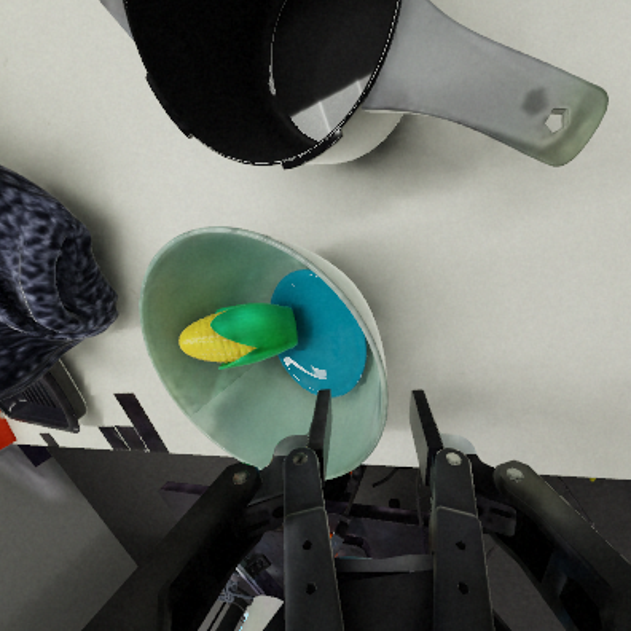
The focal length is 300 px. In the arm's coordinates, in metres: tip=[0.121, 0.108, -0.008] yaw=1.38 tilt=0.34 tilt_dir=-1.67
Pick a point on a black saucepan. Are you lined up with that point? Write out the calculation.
Black saucepan: at (321, 86)
Going straight down, the gripper lands at: (380, 382)
Error right in the image ~ -0.062 m
Error up in the image ~ 0.155 m
Image right, in the arm's axes = (cos(yaw), sin(yaw)) = (cos(1.38), sin(1.38)) = (0.190, 0.982)
Image up, in the arm's axes = (-sin(yaw), cos(yaw)) = (-0.982, 0.190)
Move = error right * image right + error up * image up = -0.062 * (0.190, 0.982) + 0.155 * (-0.982, 0.190) = (-0.164, -0.031) m
New position = tip + move = (0.121, 0.108) + (-0.164, -0.031) = (-0.043, 0.077) m
Length of the move = sqrt((-0.164)**2 + (-0.031)**2) = 0.167 m
Lined up (within 0.02 m)? 0.167 >= 0.02, so no
